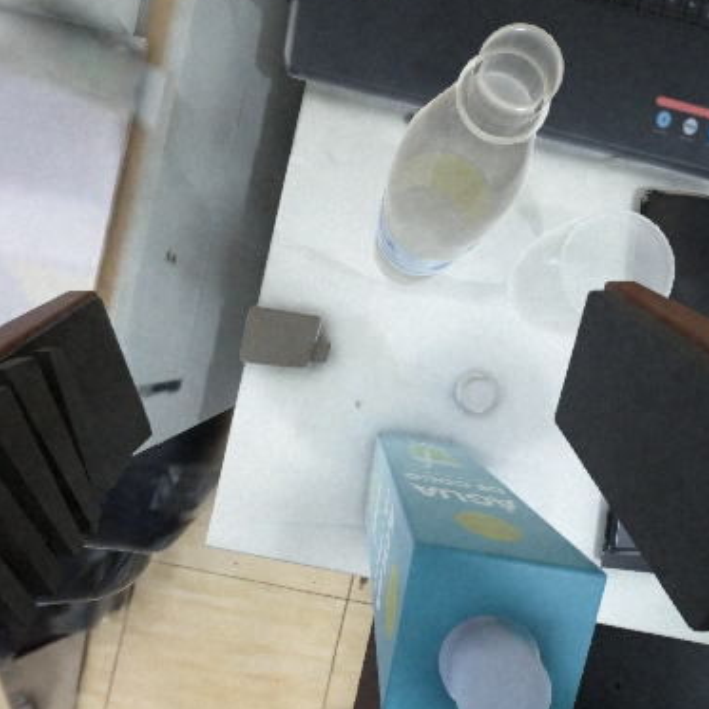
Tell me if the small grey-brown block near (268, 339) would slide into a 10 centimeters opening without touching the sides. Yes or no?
yes

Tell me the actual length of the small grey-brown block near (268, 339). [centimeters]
Somewhere around 7.3 centimeters.

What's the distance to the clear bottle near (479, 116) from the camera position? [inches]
5.2 inches.

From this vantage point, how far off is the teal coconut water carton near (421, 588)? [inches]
The camera is 5.9 inches from the teal coconut water carton near (421, 588).

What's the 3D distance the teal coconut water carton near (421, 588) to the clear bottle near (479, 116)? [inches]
Around 6.5 inches.

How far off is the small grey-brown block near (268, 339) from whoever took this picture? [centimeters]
The small grey-brown block near (268, 339) sits about 33.2 centimeters away.

